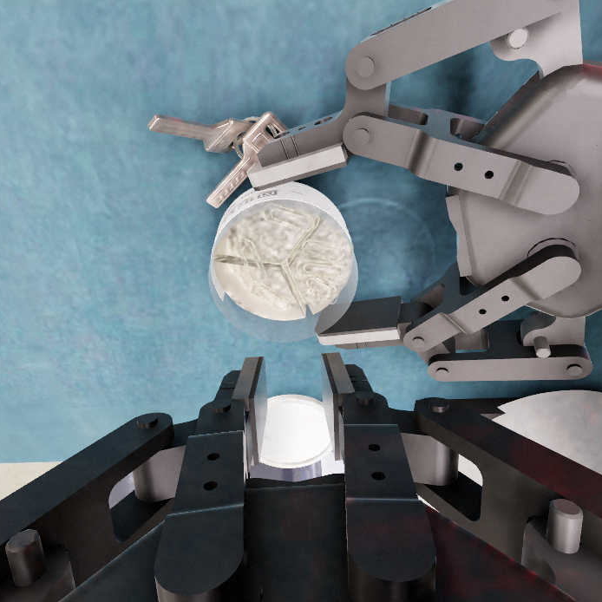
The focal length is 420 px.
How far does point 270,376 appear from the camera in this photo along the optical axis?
23.4 cm

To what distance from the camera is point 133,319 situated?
0.692ft

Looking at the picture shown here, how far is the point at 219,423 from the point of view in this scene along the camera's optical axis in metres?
0.11

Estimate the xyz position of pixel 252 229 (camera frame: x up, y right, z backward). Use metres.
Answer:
(0.028, -0.019, -0.168)

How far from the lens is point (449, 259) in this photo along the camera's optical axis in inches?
7.97

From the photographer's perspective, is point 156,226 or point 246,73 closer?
point 246,73

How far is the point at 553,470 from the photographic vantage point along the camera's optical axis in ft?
0.27

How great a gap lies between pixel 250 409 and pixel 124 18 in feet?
0.46

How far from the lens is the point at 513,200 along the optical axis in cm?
12.4

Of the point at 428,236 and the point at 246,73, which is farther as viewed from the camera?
the point at 428,236

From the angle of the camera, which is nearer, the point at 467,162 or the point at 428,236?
the point at 467,162

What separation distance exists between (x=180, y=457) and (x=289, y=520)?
0.142 feet

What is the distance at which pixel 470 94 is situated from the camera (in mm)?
167

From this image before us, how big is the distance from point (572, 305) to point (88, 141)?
19.1 centimetres

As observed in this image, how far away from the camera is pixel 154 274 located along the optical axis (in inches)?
7.84

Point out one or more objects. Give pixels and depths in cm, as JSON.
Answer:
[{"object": "round clear container", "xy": [267, 330], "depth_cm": 18.3}, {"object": "silver keychain", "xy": [230, 129], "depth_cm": 15.8}]

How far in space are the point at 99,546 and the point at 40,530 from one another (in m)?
0.02

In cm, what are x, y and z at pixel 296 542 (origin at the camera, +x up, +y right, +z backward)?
(-4.0, -0.1, -7.0)
